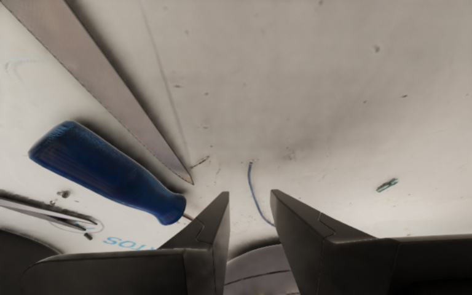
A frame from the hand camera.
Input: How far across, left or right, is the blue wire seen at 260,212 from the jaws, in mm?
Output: right 15 mm
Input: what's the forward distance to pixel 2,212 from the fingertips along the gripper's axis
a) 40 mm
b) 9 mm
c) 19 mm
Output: a)
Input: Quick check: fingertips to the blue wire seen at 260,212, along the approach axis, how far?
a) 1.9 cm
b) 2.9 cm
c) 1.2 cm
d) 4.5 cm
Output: d)
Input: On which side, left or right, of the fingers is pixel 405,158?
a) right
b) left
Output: a)
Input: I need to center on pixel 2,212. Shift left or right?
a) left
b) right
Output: a)
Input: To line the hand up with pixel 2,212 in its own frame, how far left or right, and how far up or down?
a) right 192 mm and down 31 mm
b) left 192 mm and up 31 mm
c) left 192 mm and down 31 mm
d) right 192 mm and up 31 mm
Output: c)
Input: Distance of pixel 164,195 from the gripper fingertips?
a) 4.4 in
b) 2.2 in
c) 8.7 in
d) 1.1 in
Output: b)
